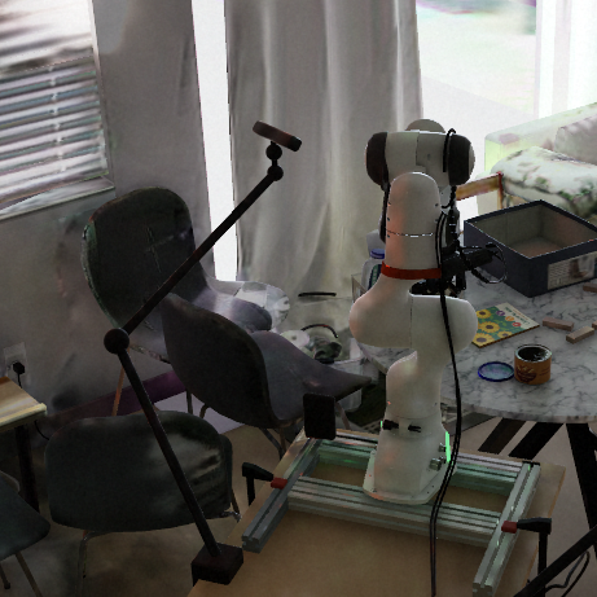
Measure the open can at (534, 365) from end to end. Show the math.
True size ≈ 8.5 cm
Opposite edges: (514, 365), (551, 365)
Size in pixels = 551 - 514 = 37 px
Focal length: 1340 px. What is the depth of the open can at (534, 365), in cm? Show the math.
Distance from the camera = focal length * true size / size in pixels = 1340 * 8.5 / 37 = 307.8 cm
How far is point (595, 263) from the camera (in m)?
3.573
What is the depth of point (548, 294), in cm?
353.2
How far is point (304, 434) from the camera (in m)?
3.052
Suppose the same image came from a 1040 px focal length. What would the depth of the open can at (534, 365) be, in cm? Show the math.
Distance from the camera = focal length * true size / size in pixels = 1040 * 8.5 / 37 = 238.9 cm
